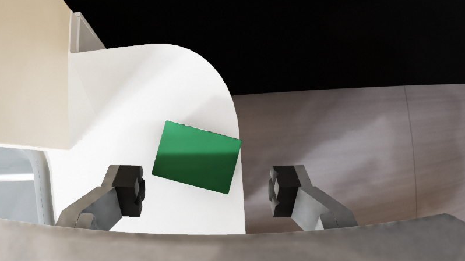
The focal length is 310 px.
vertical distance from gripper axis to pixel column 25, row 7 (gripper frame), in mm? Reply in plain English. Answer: You need 78 mm up.
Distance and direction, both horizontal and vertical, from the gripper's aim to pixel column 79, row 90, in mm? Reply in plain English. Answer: 78 mm to the left and 20 mm up.
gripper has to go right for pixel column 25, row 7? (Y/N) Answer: N.
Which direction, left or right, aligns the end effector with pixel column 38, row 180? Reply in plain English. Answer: I'd say left.
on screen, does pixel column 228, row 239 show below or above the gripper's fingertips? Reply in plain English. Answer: In the frame, pixel column 228, row 239 is below the gripper's fingertips.
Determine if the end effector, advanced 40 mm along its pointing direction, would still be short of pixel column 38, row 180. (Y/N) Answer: N.
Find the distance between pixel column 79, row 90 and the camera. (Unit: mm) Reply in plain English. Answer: I'd say 179 mm.
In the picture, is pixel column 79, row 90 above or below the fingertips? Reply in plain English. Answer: Pixel column 79, row 90 appears above the fingertips in the picture.
